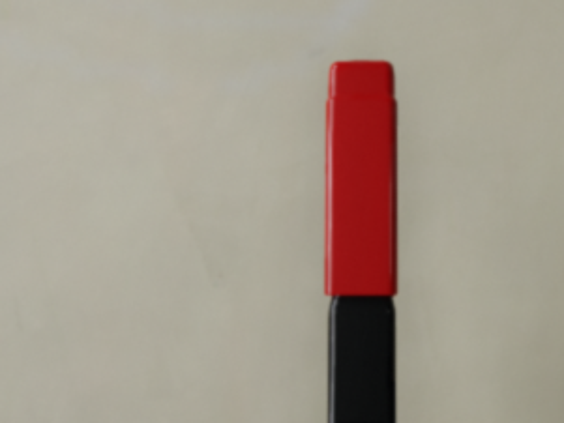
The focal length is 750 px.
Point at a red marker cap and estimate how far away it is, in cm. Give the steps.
Location: (370, 229)
Edge pixels: (361, 60), (361, 295)
Apparent size = 295 - 60 = 235 px
Real size ≈ 3.5 cm
Distance = focal length · real size / apparent size = 750 · 3.5 / 235 = 11.2 cm
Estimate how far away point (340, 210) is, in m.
0.11
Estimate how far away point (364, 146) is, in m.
0.11
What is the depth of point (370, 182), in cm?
10.8
